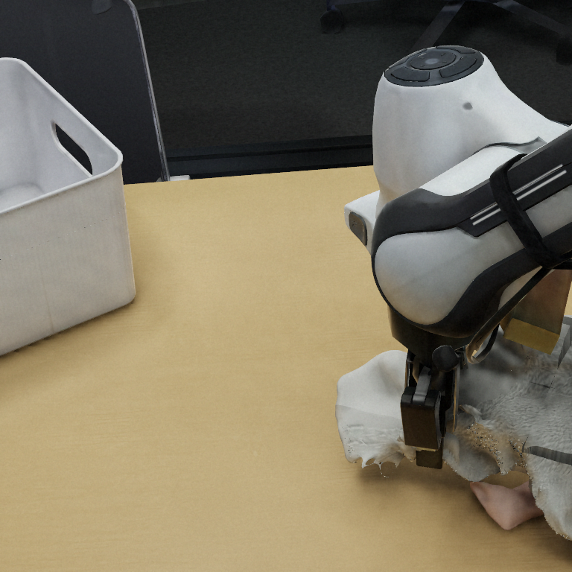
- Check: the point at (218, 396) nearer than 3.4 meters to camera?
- yes
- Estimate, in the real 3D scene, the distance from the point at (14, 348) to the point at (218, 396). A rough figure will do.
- approx. 0.2 meters
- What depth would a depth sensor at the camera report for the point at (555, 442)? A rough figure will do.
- approx. 1.2 meters
